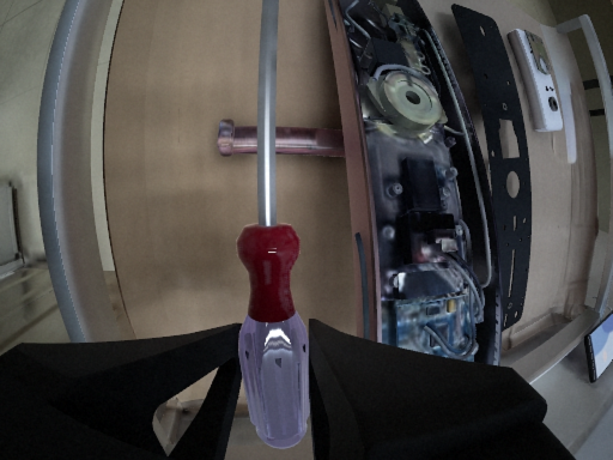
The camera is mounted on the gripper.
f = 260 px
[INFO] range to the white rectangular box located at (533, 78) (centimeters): 20.3
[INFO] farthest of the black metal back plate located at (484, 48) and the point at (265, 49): black metal back plate located at (484, 48)
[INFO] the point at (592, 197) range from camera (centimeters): 24.7
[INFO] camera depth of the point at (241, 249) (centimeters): 7.1
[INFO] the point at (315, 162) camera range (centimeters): 19.9
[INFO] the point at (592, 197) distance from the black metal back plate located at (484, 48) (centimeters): 32.3
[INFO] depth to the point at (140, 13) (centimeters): 13.1
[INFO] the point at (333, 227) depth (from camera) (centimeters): 20.9
